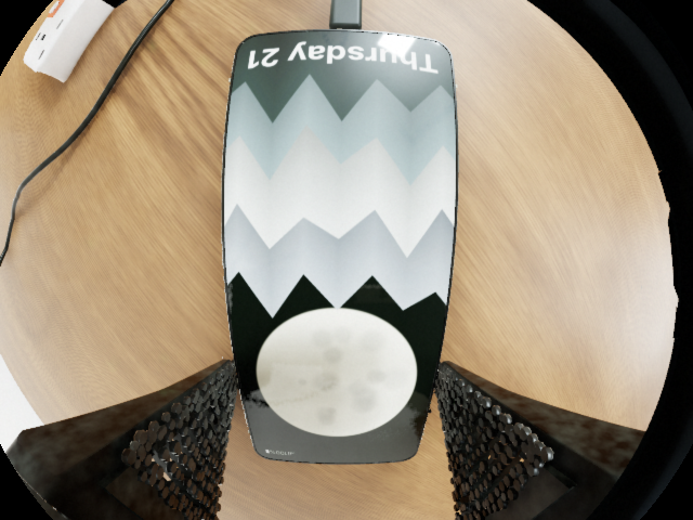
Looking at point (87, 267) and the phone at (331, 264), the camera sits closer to the phone at (331, 264).
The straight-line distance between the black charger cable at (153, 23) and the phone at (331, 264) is 16.1 cm.
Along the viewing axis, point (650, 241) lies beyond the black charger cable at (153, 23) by 2.7 cm.
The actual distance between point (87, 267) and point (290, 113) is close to 13.9 cm.
